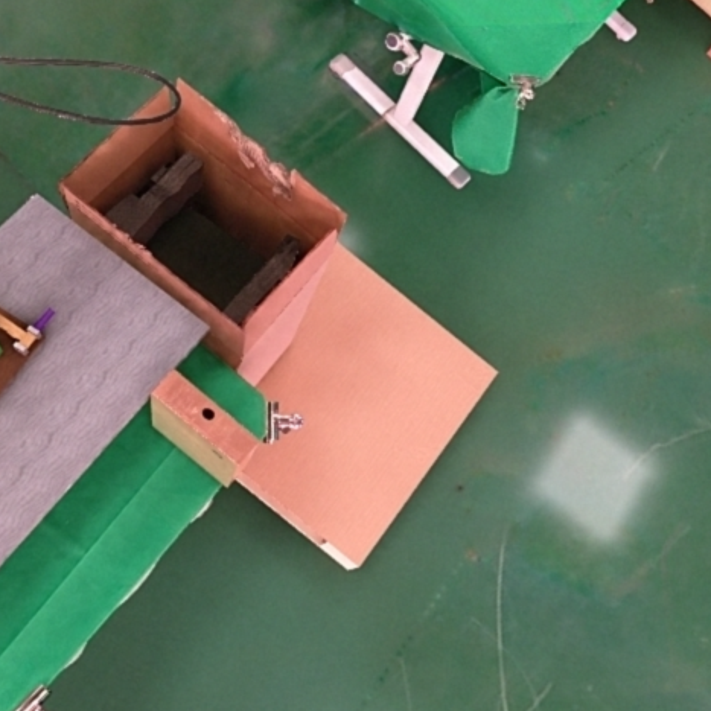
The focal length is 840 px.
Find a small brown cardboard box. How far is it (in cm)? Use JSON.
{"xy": [174, 393], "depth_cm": 131.4}
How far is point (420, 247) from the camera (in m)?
2.547
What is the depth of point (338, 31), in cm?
271.3
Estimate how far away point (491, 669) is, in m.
2.213
